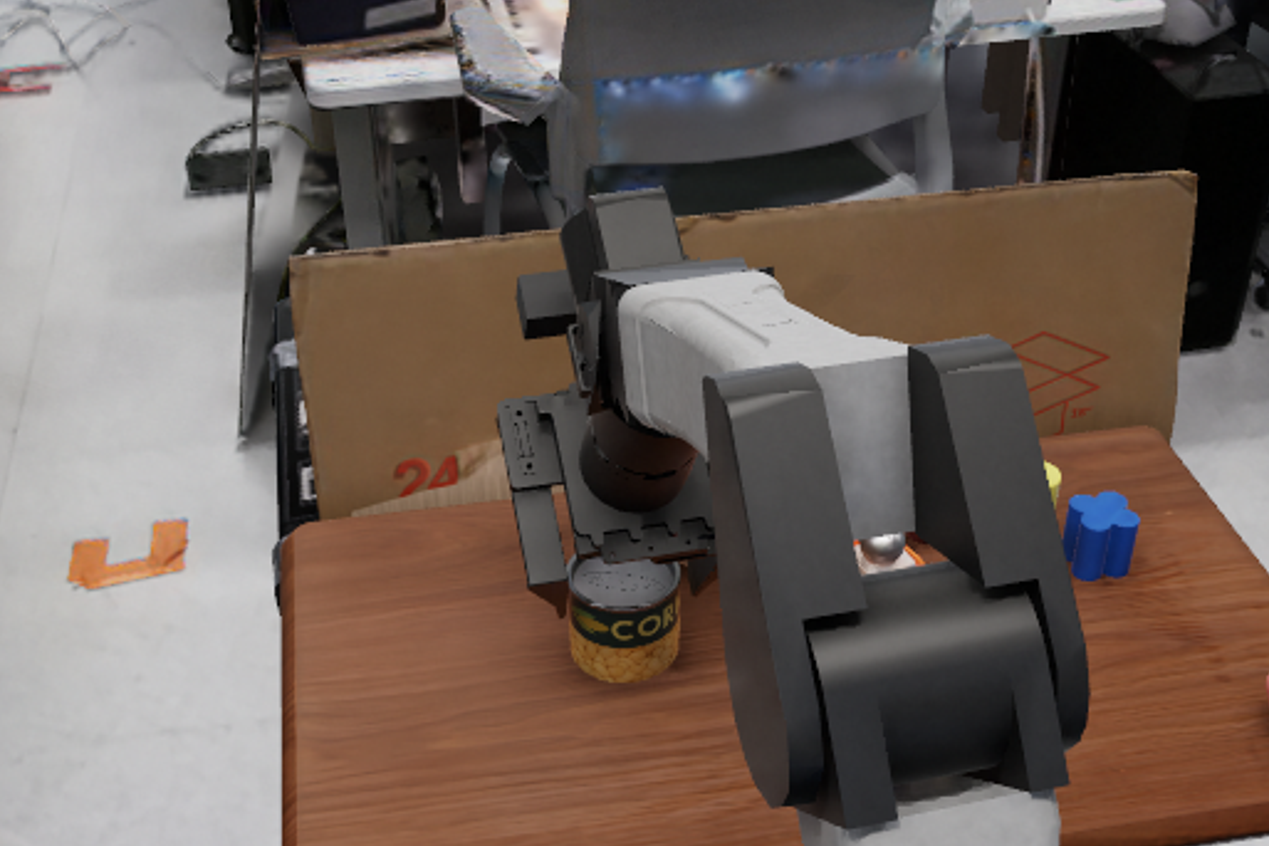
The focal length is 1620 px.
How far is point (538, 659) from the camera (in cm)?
94.0
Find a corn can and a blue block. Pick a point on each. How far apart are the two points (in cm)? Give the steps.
Corn can: pixel (614, 654), depth ≈ 90.8 cm
Blue block: pixel (1087, 550), depth ≈ 97.9 cm
Difference in the image plane ≈ 29.0 cm
Depth difference = 97.9 - 90.8 = 7.1 cm
Total distance = sqrt(difference in the image plane^2 + depth difference^2) = sqrt(29.0^2 + 7.1^2) = 29.9 cm
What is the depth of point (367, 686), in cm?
92.3
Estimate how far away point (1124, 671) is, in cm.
92.8
